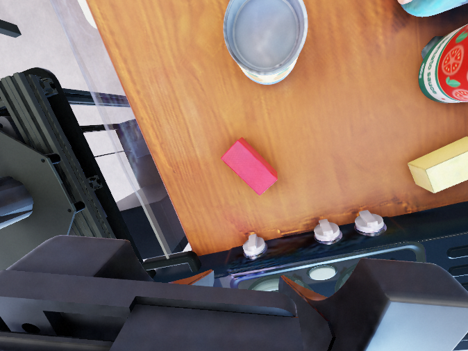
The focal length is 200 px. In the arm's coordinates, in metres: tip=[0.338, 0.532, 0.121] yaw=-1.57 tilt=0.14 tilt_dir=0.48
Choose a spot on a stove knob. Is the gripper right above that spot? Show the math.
Stove knob: at (249, 248)
Where the gripper would land: (258, 206)
Gap right in the image ≈ -0.006 m
Gap up in the image ≈ -0.043 m
Image right, in the arm's axes = (cos(yaw), sin(yaw)) = (cos(-1.57), sin(-1.57)) = (0.001, -1.000)
Image up, in the arm's axes = (-sin(yaw), cos(yaw)) = (1.000, 0.001)
Move = gap right × image right + gap up × image up = -0.006 × (0.001, -1.000) + (-0.043) × (1.000, 0.001) = (-0.043, 0.006) m
New position = tip + move = (0.338, 0.532) + (-0.043, 0.006) = (0.295, 0.538) m
Distance to move = √((-0.043)² + 0.006²) = 0.043 m
Lined up (within 0.02 m)? 0.043 ≥ 0.02, so no
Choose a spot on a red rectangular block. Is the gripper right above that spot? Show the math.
Red rectangular block: at (259, 174)
Where the gripper would land: (258, 206)
Gap right in the image ≈ 0.000 m
Gap up in the image ≈ 0.052 m
Image right, in the arm's axes = (cos(yaw), sin(yaw)) = (cos(-1.57), sin(-1.57)) = (0.001, -1.000)
Image up, in the arm's axes = (-sin(yaw), cos(yaw)) = (1.000, 0.001)
Move = gap right × image right + gap up × image up = 0.000 × (0.001, -1.000) + 0.052 × (1.000, 0.001) = (0.052, 0.000) m
New position = tip + move = (0.338, 0.532) + (0.052, 0.000) = (0.390, 0.532) m
Distance to move = √(0.052² + 0.000²) = 0.052 m
Lined up (within 0.02 m)? 0.052 ≥ 0.02, so no
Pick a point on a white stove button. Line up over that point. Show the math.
White stove button: at (318, 272)
Where the gripper would land: (258, 206)
Gap right in the image ≈ 0.075 m
Gap up in the image ≈ -0.053 m
Image right, in the arm's axes = (cos(yaw), sin(yaw)) = (cos(-1.57), sin(-1.57)) = (0.001, -1.000)
Image up, in the arm's axes = (-sin(yaw), cos(yaw)) = (1.000, 0.001)
Move = gap right × image right + gap up × image up = 0.075 × (0.001, -1.000) + (-0.053) × (1.000, 0.001) = (-0.053, -0.075) m
New position = tip + move = (0.338, 0.532) + (-0.053, -0.075) = (0.285, 0.457) m
Distance to move = √((-0.053)² + (-0.075)²) = 0.092 m
Lined up to begin with (within 0.02 m)? 0.092 ≥ 0.02, so no
